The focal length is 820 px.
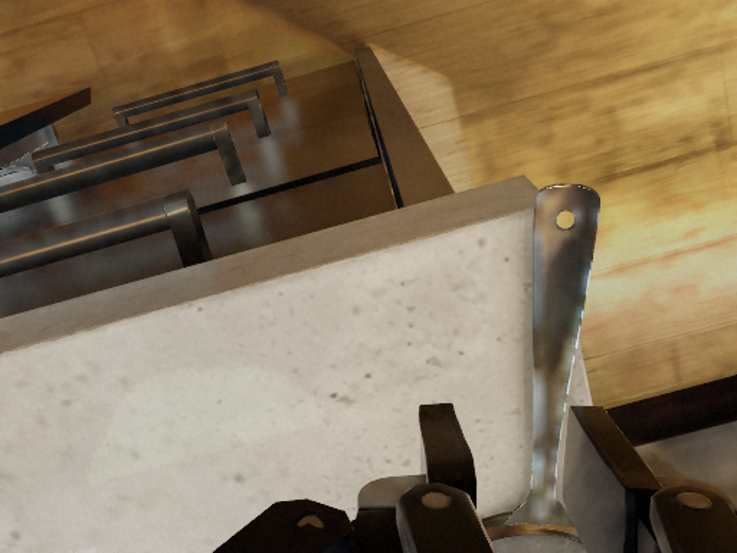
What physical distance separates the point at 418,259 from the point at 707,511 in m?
0.118

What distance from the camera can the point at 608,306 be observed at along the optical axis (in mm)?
1225

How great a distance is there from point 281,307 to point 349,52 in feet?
3.005

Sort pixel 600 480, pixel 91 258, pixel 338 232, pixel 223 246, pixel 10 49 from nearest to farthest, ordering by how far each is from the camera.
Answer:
pixel 600 480 → pixel 338 232 → pixel 223 246 → pixel 91 258 → pixel 10 49

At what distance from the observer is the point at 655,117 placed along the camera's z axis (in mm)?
1134

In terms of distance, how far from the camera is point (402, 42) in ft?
3.575

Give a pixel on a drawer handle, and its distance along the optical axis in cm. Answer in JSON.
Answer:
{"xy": [242, 77], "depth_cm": 79.8}

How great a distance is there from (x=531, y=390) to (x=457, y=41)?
0.922 metres

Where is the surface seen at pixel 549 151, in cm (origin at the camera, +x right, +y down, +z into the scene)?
(25.1, -17.3, 114.5)

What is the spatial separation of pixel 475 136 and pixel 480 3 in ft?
0.568

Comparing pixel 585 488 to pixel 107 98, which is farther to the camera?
pixel 107 98

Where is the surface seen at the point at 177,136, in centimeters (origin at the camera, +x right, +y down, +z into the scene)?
(-10.2, -7.5, 44.1)

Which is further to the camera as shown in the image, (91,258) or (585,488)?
(91,258)

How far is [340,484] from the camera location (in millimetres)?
247

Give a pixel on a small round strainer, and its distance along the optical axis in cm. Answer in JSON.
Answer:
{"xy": [560, 300], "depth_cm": 22.5}

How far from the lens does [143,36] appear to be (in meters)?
1.076

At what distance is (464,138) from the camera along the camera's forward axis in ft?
3.724

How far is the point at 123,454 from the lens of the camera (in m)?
0.241

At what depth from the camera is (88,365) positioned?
0.760 feet
